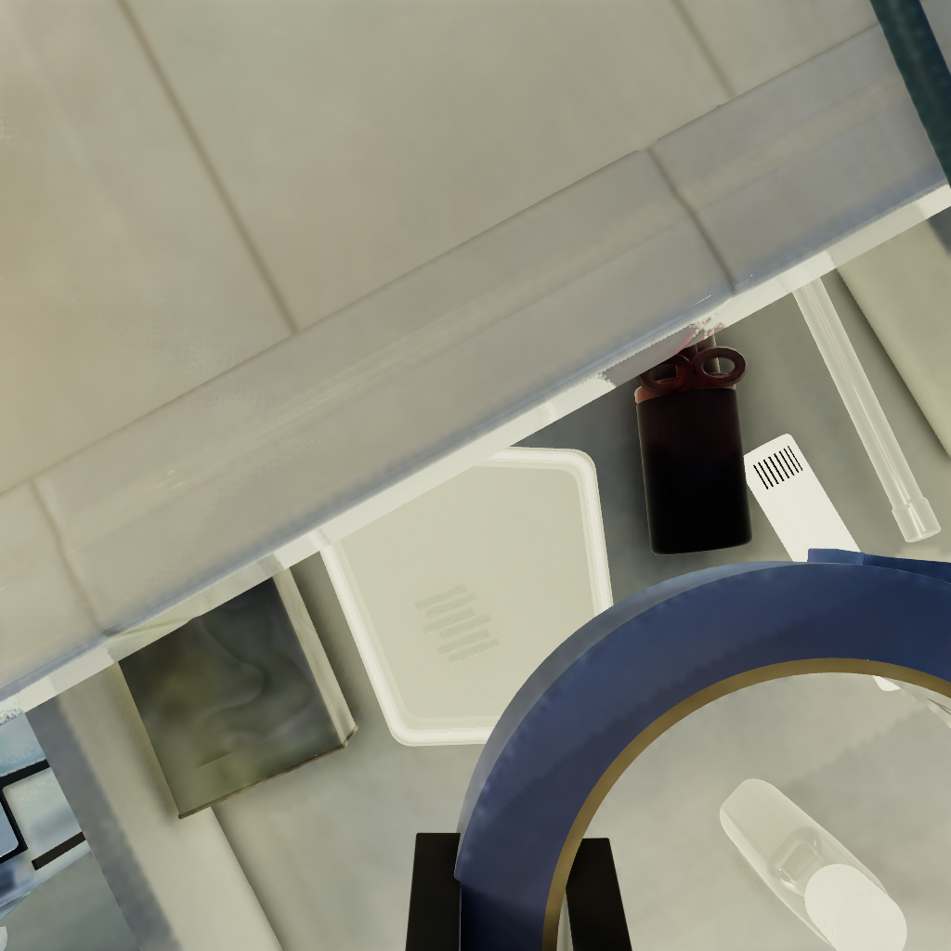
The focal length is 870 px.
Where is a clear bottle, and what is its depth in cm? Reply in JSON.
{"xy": [799, 846], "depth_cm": 28.8}
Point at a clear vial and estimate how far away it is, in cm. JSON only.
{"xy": [913, 527], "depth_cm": 35.1}
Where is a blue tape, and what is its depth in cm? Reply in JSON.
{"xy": [655, 677], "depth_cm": 12.0}
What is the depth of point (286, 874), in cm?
36.1
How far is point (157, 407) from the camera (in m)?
0.196
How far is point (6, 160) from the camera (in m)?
0.201
